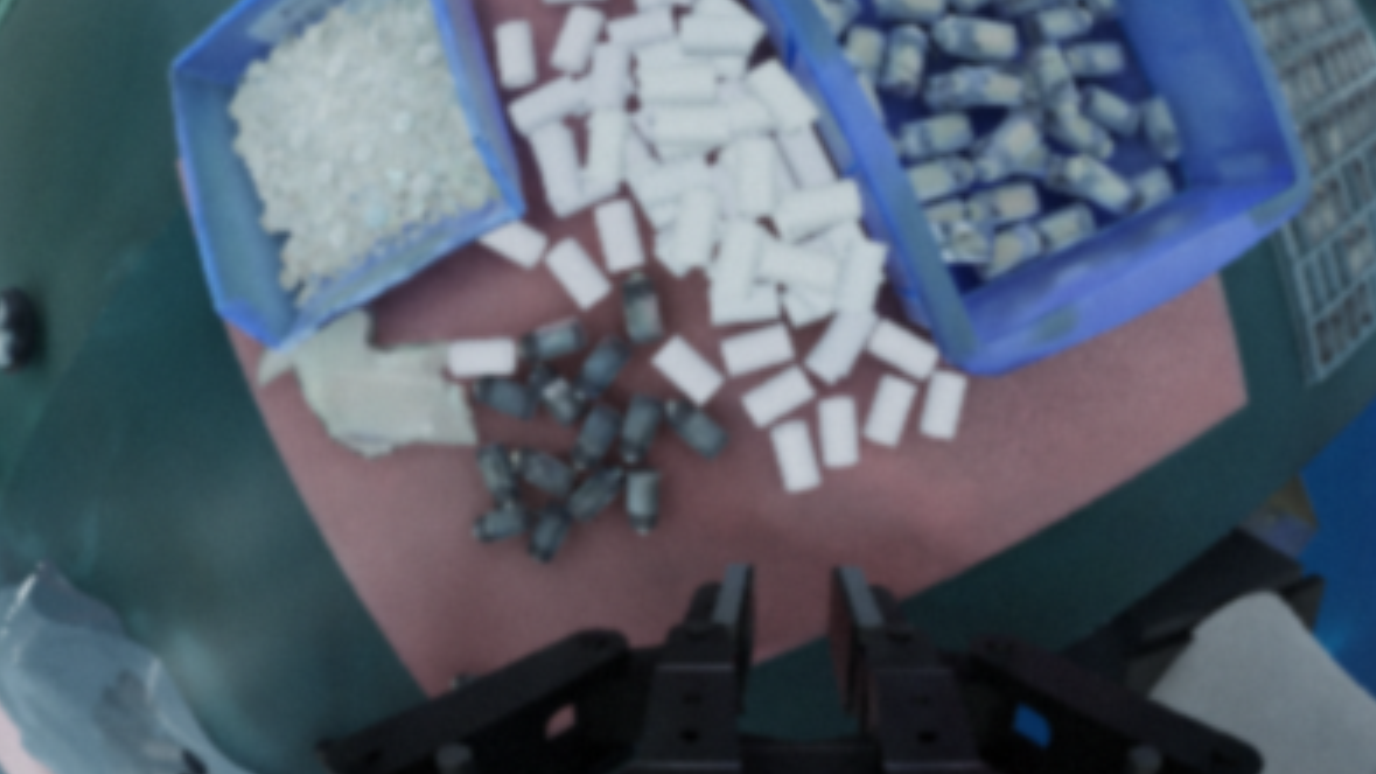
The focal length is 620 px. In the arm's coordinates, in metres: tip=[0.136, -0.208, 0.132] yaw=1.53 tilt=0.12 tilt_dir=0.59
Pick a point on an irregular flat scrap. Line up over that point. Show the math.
Irregular flat scrap: at (386, 358)
Going straight down, the gripper lands at: (768, 480)
Offset right in the image ≈ -0.158 m
Offset up in the image ≈ 0.052 m
Image right, in the arm's axes = (cos(yaw), sin(yaw)) = (cos(1.53), sin(1.53)) = (0.041, 0.999)
Image up, in the arm's axes = (-sin(yaw), cos(yaw)) = (-0.999, 0.041)
Move = offset right × image right + offset up × image up = -0.158 × (0.041, 0.999) + 0.052 × (-0.999, 0.041) = (-0.058, -0.156) m
New position = tip + move = (0.136, -0.208) + (-0.058, -0.156) = (0.078, -0.364) m
Length of the move = √((-0.058)² + (-0.156)²) = 0.166 m
Lined up already (within 0.02 m)? 0.166 ≥ 0.02, so no
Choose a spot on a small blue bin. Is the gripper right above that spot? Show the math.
Small blue bin: at (239, 236)
Going straight down, the gripper lands at: (768, 480)
Offset right in the image ≈ -0.205 m
Offset up in the image ≈ 0.107 m
Image right, in the arm's axes = (cos(yaw), sin(yaw)) = (cos(1.53), sin(1.53)) = (0.041, 0.999)
Image up, in the arm's axes = (-sin(yaw), cos(yaw)) = (-0.999, 0.041)
Move = offset right × image right + offset up × image up = -0.205 × (0.041, 0.999) + 0.107 × (-0.999, 0.041) = (-0.115, -0.200) m
New position = tip + move = (0.136, -0.208) + (-0.115, -0.200) = (0.021, -0.408) m
Length of the move = √((-0.115)² + (-0.200)²) = 0.231 m
Lined up (within 0.02 m)? 0.231 ≥ 0.02, so no
